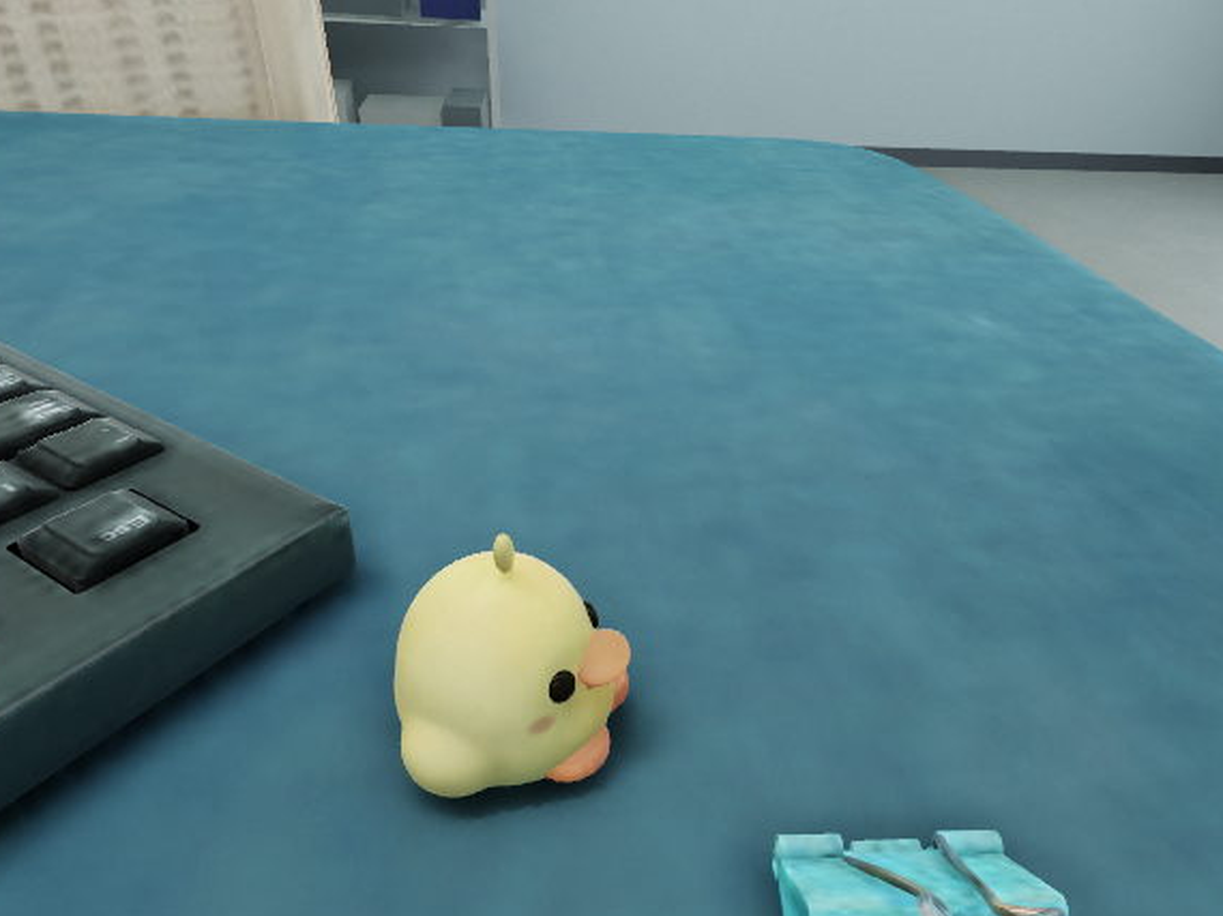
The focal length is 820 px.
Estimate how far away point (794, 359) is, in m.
0.254
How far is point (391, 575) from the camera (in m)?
0.159
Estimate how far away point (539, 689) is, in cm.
11.4
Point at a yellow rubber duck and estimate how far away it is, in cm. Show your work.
Pixel: (501, 711)
Edges: (496, 538), (525, 782)
Span in the image = sqrt((525 - 496)**2 + (782 - 538)**2) = 246 px
Actual span ~ 3.6 cm
Depth = focal length * actual span / span in the image = 820 * 3.6 / 246 = 12.0 cm
